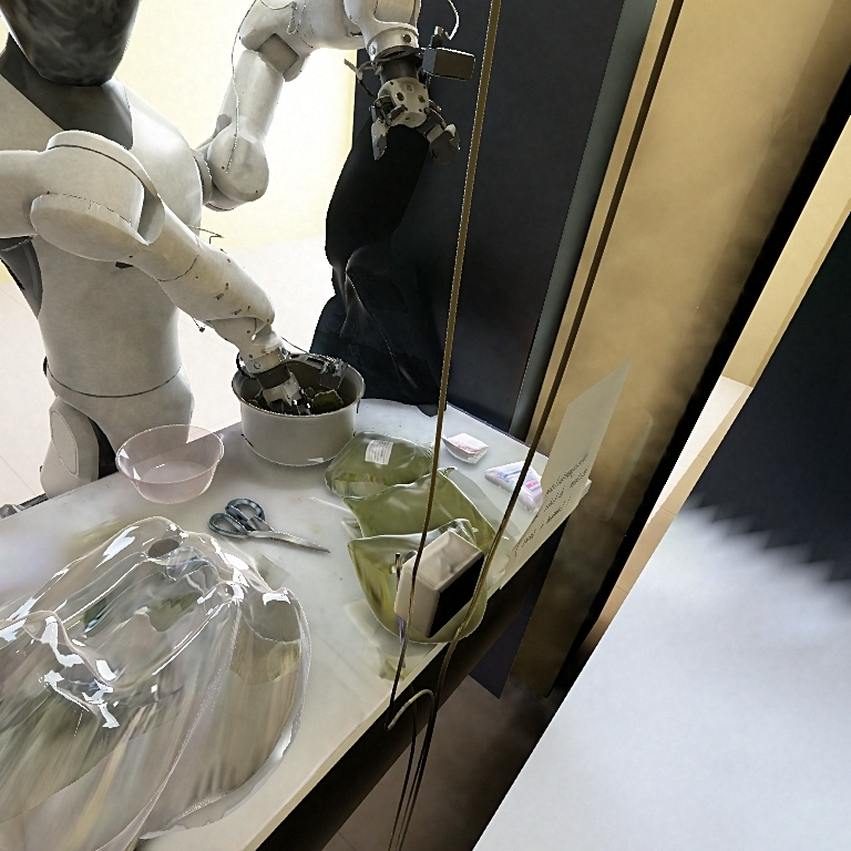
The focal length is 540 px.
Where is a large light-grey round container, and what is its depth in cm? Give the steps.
Pixel: (276, 447)
Endpoints: (241, 419), (355, 413)
Span in pixels = √((355 − 241)² + (419 − 413)²) = 114 px
Actual span ≈ 20.2 cm
Depth = focal length × actual span / span in pixels = 540 × 20.2 / 114 = 95.7 cm
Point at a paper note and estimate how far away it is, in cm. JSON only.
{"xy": [559, 489], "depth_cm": 75.4}
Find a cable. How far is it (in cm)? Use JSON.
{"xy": [482, 94], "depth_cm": 26.6}
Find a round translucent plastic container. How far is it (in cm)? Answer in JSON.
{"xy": [161, 451], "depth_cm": 94.8}
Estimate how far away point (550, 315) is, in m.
1.09
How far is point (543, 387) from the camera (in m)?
1.20
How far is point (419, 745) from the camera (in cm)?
141.8
